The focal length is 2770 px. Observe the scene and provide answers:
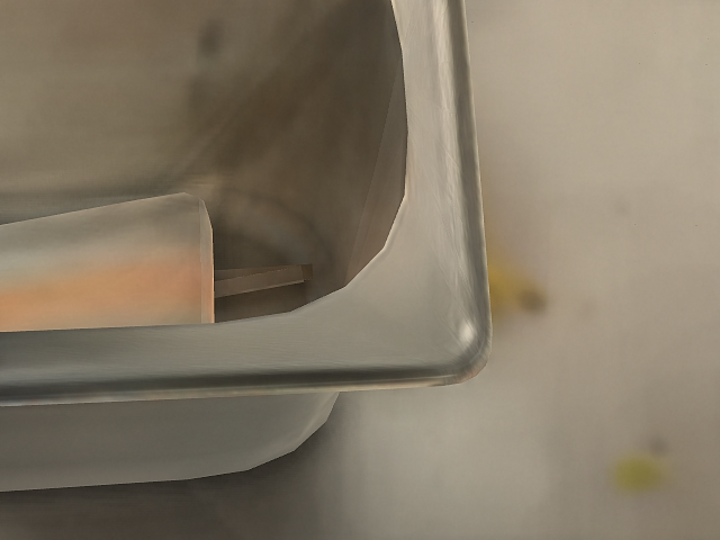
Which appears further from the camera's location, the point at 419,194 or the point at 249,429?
the point at 249,429

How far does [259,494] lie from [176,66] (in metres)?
0.087

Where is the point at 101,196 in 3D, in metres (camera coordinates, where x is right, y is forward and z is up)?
(-0.054, 0.579, 0.015)

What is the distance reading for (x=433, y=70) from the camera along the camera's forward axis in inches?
19.21

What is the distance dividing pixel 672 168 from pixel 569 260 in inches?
1.24

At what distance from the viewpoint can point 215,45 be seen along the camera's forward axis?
0.541 m

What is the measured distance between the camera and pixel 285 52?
1.764 feet

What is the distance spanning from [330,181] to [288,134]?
0.043ft

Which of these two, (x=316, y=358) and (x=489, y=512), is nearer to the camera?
(x=316, y=358)

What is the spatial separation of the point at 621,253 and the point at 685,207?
1.8 cm

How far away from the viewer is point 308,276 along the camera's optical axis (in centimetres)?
57.2

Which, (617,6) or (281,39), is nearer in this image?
(281,39)

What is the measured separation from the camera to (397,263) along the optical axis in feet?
1.543

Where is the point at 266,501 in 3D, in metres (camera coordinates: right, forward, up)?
(-0.019, 0.555, -0.046)

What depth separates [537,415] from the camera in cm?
56.3

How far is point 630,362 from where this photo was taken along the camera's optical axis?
568 mm

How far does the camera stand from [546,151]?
0.591m
